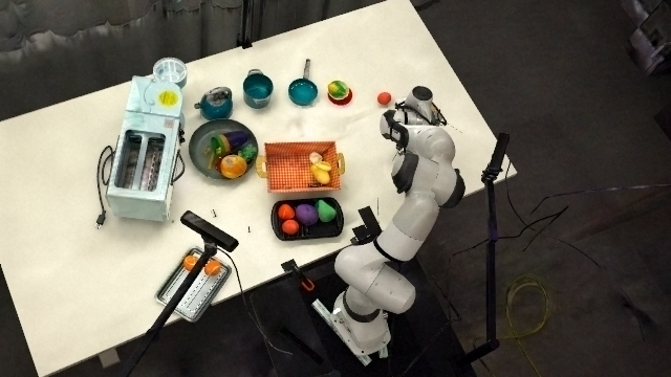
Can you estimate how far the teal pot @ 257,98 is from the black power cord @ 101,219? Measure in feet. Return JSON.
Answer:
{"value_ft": 2.3}
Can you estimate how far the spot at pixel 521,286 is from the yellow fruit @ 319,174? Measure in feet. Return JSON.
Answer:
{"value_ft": 4.6}
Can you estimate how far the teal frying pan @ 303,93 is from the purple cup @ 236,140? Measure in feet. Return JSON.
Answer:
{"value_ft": 1.2}
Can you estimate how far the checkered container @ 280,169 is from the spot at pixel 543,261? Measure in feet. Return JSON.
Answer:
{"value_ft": 5.2}
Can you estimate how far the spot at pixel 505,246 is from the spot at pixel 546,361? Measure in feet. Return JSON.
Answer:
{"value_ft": 1.9}
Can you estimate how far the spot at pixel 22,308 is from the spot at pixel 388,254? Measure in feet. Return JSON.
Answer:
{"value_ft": 3.9}
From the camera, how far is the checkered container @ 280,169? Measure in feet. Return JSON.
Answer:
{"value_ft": 8.3}
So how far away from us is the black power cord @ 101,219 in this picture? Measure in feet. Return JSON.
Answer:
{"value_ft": 7.8}
